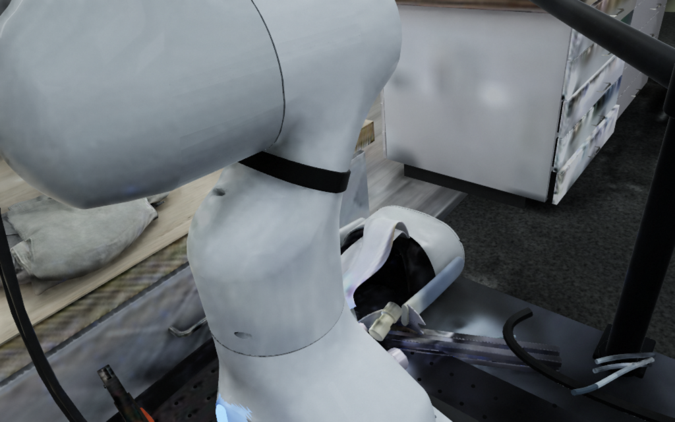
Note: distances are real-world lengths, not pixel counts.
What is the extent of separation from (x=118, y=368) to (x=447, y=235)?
1.443 ft

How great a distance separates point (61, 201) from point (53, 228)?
378mm

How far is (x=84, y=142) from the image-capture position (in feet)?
0.705

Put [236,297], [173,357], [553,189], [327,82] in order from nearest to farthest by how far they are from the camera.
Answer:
[327,82], [236,297], [173,357], [553,189]

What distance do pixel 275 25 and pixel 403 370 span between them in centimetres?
29.5

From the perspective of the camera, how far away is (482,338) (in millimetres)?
553

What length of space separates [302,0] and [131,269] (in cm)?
42.5

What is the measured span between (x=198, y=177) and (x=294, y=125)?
0.063 m

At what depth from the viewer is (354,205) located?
917 millimetres

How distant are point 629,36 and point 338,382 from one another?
1.316ft

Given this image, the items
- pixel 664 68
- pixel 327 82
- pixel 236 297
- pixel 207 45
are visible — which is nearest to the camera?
pixel 207 45

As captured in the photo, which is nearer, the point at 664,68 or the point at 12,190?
the point at 664,68

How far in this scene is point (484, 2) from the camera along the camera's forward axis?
1747 mm

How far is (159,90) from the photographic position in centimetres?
22.4

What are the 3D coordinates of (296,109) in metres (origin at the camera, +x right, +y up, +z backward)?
(-0.023, 0.057, -0.284)

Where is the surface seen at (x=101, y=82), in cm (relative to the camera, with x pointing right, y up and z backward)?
(-10.1, 5.5, -21.3)

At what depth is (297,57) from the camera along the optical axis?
26.9 cm

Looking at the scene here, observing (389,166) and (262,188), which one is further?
(389,166)

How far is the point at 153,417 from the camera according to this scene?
52.9 centimetres

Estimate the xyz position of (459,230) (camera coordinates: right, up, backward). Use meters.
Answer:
(0.494, -0.079, -2.027)

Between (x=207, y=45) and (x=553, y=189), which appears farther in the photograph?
(x=553, y=189)

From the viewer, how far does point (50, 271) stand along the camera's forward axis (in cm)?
54.0

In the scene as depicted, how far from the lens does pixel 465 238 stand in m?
1.978
